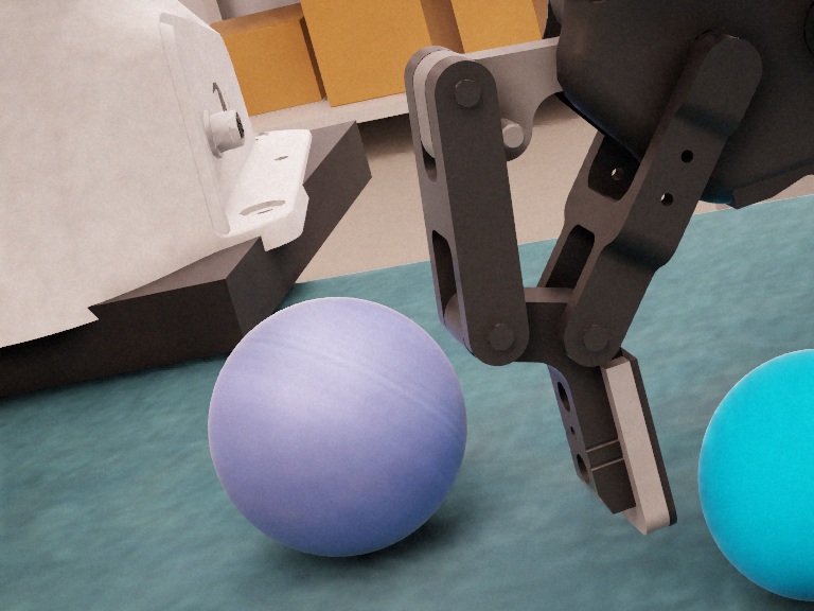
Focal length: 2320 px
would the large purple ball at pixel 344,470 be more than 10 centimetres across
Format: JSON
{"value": false}

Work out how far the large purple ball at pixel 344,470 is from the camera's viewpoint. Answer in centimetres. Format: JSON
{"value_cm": 54.1}

